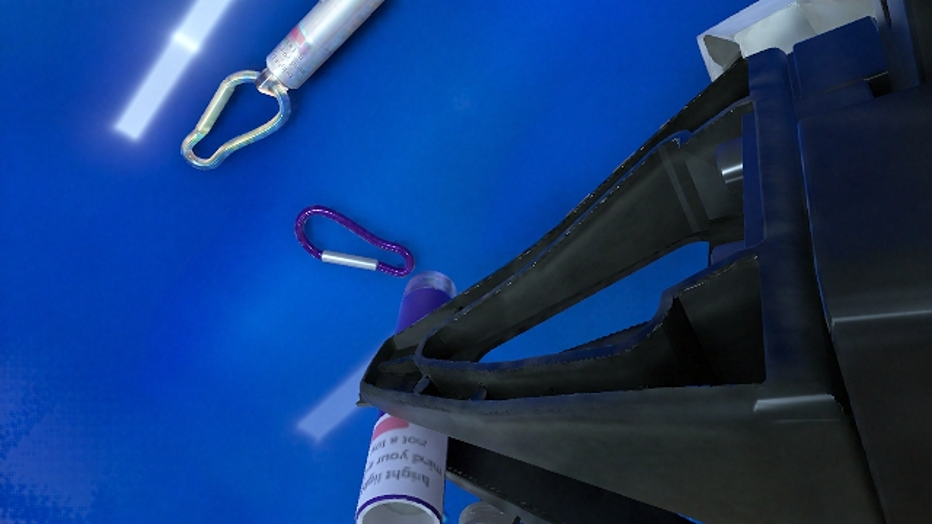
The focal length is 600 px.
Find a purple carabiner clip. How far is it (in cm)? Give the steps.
Location: (305, 240)
Edge pixels: (295, 219), (406, 275)
Size in pixels = sqrt((406 - 295)**2 + (275 - 219)**2) = 124 px
True size ~ 4.6 cm
Distance from the camera = focal length * true size / size in pixels = 600 * 4.6 / 124 = 22.3 cm
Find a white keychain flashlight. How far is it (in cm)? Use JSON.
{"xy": [332, 19], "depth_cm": 17.6}
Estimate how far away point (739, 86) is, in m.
0.084
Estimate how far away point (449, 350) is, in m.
0.100
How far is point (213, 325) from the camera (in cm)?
25.1
